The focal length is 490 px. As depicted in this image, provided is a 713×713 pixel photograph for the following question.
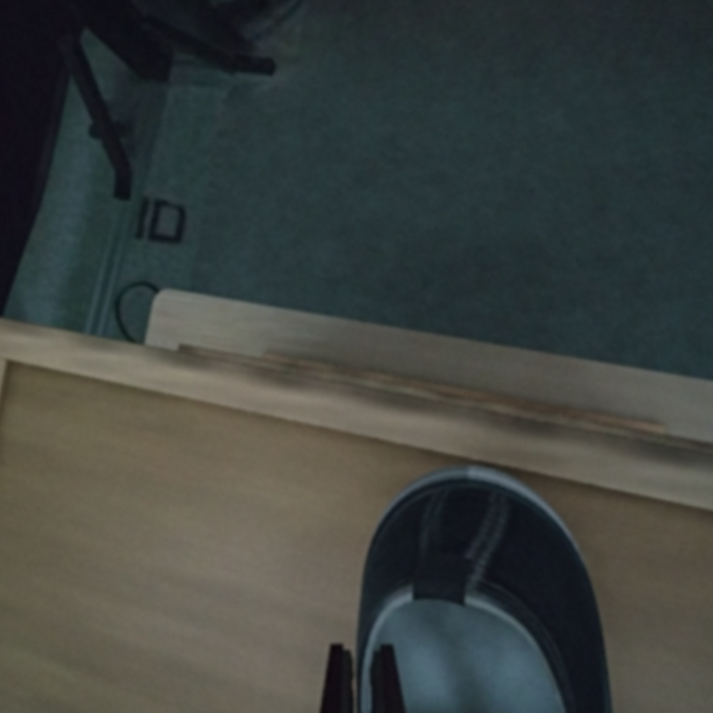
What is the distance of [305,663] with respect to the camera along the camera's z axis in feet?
0.721

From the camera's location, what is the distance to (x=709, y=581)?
0.188 metres

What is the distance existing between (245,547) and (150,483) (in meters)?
0.057

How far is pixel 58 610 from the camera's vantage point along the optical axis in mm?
249

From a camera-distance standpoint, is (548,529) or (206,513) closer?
(548,529)

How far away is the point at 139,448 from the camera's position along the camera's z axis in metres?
0.243

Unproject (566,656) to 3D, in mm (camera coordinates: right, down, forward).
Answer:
(42, 60, 99)

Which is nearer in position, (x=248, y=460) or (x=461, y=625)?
(x=461, y=625)

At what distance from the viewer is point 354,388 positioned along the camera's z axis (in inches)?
8.55

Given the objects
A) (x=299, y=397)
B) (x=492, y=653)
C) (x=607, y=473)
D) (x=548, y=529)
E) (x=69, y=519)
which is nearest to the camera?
(x=548, y=529)

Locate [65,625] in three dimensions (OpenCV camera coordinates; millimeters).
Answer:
(-146, 135, 247)

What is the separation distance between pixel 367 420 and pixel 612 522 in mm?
106

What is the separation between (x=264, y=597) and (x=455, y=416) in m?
0.121

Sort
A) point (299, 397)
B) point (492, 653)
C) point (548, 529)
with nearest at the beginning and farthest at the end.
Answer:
point (548, 529) → point (492, 653) → point (299, 397)

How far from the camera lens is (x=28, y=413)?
0.259m

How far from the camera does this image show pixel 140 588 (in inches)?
9.42

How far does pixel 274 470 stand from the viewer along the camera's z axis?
22.8 centimetres

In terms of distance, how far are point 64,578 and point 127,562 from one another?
0.124ft

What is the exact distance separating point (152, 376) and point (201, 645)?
129 millimetres

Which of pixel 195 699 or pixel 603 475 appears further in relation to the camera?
pixel 195 699

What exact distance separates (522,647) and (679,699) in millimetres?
101

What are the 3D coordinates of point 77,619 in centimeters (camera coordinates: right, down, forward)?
(-13.9, 13.1, 24.6)

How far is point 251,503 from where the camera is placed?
0.229m
